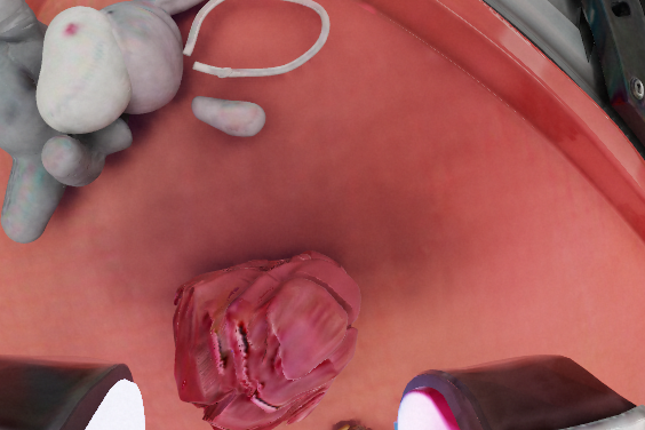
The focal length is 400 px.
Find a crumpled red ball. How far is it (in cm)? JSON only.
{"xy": [259, 319], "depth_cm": 8.4}
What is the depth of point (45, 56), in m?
0.071
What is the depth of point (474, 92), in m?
0.111
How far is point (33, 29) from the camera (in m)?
0.076
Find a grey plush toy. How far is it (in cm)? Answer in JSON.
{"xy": [81, 78], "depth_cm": 7.0}
